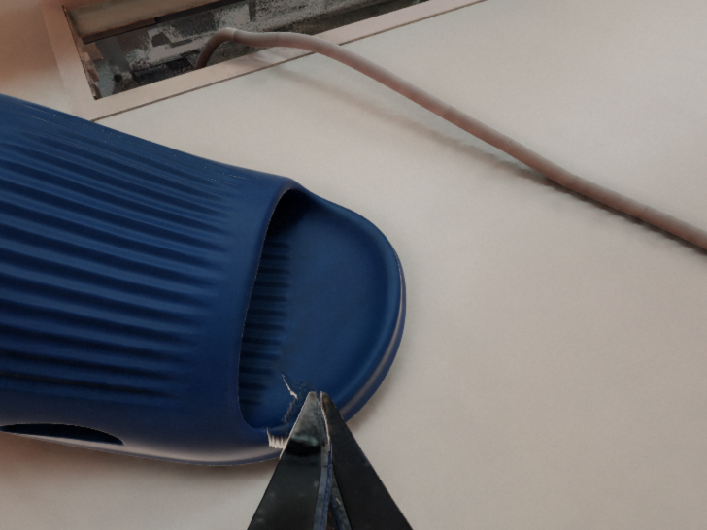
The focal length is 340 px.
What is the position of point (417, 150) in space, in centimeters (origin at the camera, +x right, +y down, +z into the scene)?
(3.2, -6.2, 20.1)

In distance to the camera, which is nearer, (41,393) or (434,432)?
(41,393)

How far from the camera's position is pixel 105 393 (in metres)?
0.081

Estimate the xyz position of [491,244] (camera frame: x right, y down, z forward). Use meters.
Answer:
(0.065, -0.009, 0.182)

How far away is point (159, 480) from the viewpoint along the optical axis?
0.369 feet

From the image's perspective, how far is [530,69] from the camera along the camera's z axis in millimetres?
243

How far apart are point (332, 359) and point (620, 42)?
293mm

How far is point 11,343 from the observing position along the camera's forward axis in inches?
2.76

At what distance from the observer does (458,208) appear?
0.188 meters

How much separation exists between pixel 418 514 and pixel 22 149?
17.2 cm

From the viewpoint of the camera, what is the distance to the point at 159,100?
18.9 centimetres

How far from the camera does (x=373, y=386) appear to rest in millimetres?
122

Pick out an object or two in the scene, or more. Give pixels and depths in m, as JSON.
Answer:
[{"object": "grey cable", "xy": [492, 135], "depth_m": 0.195}]

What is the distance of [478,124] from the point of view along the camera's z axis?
0.195 meters

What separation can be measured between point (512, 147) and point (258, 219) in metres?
0.149

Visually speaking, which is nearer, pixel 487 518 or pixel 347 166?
pixel 487 518

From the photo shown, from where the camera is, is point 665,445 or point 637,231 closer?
point 665,445

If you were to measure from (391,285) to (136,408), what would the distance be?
0.092m
